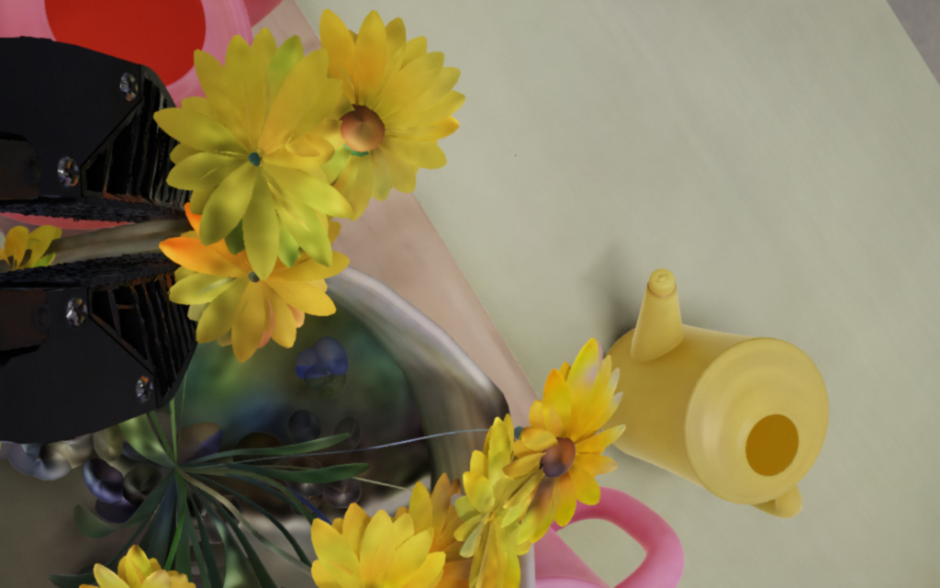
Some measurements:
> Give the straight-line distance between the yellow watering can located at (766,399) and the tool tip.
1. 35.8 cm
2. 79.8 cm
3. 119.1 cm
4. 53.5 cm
1.
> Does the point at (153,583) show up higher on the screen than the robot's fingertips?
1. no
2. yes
1.
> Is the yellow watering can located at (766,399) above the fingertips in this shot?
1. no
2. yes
1.
